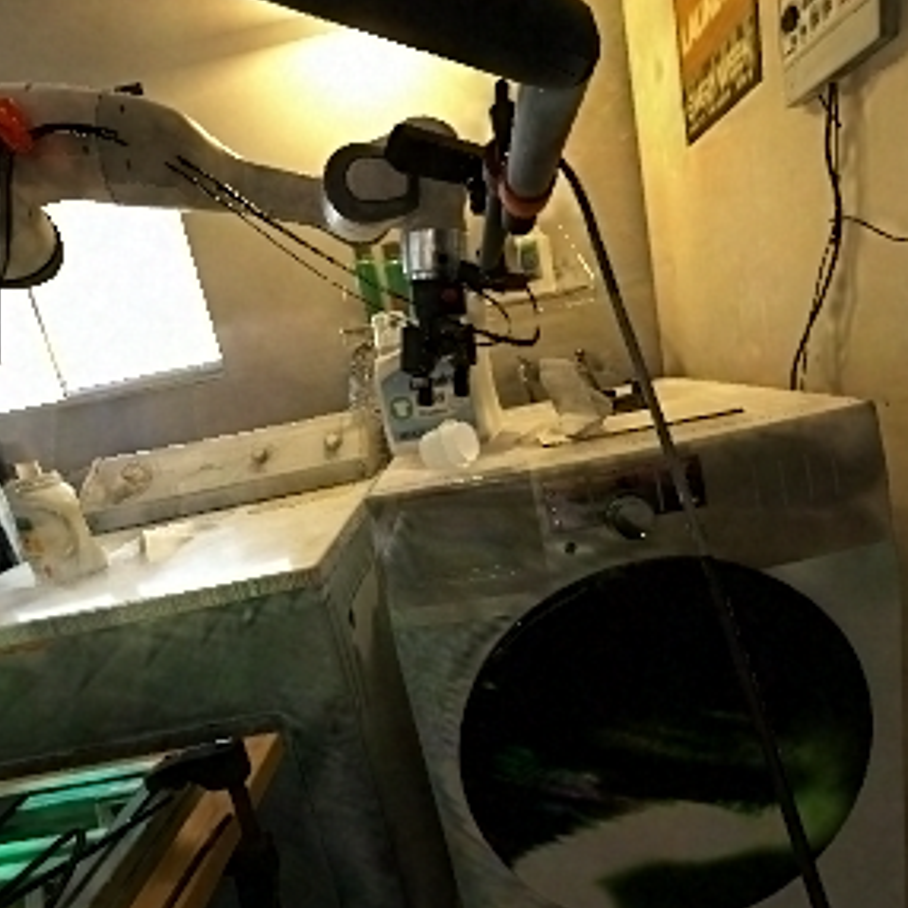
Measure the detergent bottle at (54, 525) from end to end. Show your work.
Actual size ~ 23.4 cm
Edge pixels: (28, 460), (76, 580)
Apparent size = sqrt((76 - 28)**2 + (580 - 460)**2) = 129 px
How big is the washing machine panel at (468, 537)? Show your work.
Actual size ~ 21.8 cm
Edge pixels: (377, 555), (538, 525)
Apparent size = sqrt((538 - 377)**2 + (555 - 525)**2) = 164 px
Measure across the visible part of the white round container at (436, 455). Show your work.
Actual size ~ 8.9 cm
Edge pixels: (419, 444), (479, 444)
Apparent size = 479 - 419 = 60 px
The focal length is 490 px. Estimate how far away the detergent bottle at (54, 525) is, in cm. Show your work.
Depth = focal length * actual size / apparent size = 490 * 23.4 / 129 = 88.9 cm
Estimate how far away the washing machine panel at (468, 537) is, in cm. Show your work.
Depth = focal length * actual size / apparent size = 490 * 21.8 / 164 = 65.1 cm
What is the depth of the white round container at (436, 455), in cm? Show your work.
Depth = focal length * actual size / apparent size = 490 * 8.9 / 60 = 72.7 cm
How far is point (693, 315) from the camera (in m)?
1.31
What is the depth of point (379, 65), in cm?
138.9
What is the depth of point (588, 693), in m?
0.63
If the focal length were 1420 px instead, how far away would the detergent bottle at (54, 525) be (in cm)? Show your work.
Depth = focal length * actual size / apparent size = 1420 * 23.4 / 129 = 257.6 cm
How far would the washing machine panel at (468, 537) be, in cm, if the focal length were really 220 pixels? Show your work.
Depth = focal length * actual size / apparent size = 220 * 21.8 / 164 = 29.2 cm
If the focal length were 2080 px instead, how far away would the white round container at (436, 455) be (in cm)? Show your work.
Depth = focal length * actual size / apparent size = 2080 * 8.9 / 60 = 308.5 cm
